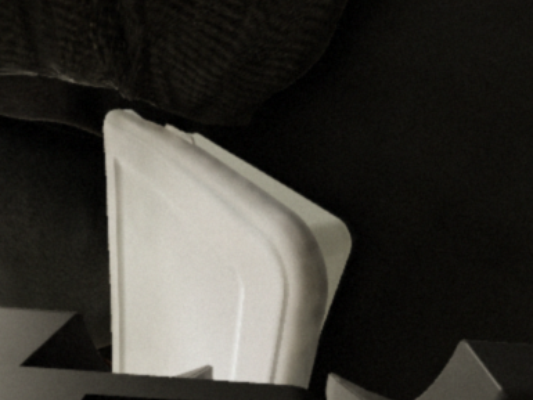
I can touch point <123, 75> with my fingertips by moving 17 centimeters left, 15 centimeters up and 23 centimeters forward.
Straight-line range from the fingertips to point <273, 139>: 29 centimeters.
